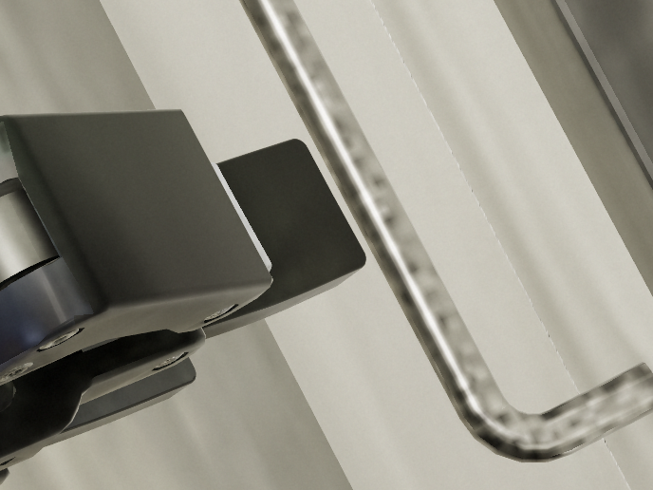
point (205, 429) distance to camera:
1311 mm
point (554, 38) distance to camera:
468 mm
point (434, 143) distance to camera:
678 mm
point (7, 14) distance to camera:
1334 mm
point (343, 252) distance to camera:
531 mm
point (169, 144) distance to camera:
476 mm
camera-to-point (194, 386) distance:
1314 mm
